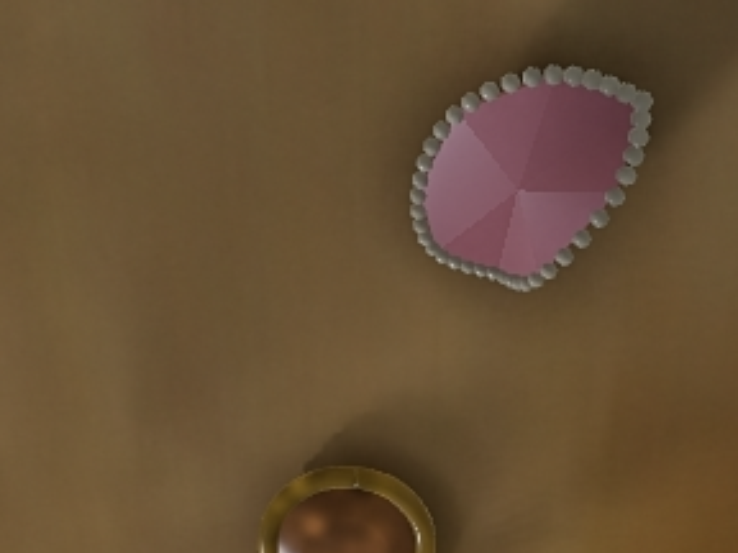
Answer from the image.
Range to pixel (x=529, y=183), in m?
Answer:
0.100 meters
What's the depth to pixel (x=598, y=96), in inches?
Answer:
3.6 inches
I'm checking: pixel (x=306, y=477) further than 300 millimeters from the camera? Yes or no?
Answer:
no
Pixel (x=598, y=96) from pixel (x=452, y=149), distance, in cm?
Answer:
1.7 centimeters
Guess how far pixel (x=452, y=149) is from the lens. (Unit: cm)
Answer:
10.1 centimeters
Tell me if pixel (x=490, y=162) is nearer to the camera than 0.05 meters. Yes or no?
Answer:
no
